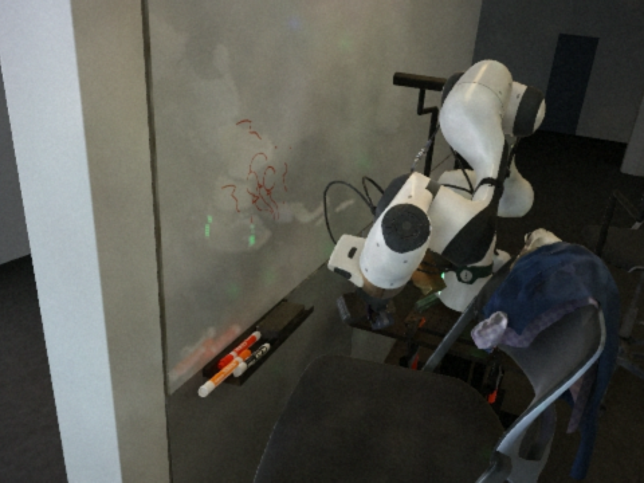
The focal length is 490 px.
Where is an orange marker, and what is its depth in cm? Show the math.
Pixel: (213, 384)
Opposite edges: (199, 395), (240, 358)
Span in the image = √((240 - 199)² + (395 - 358)²) = 55 px
Real span ≈ 10.1 cm
Distance = focal length × real span / span in the image = 490 × 10.1 / 55 = 90.0 cm
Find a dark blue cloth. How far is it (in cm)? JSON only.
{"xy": [562, 269], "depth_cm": 85.2}
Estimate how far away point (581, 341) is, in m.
0.730
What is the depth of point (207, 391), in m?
0.851
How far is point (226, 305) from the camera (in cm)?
93.3
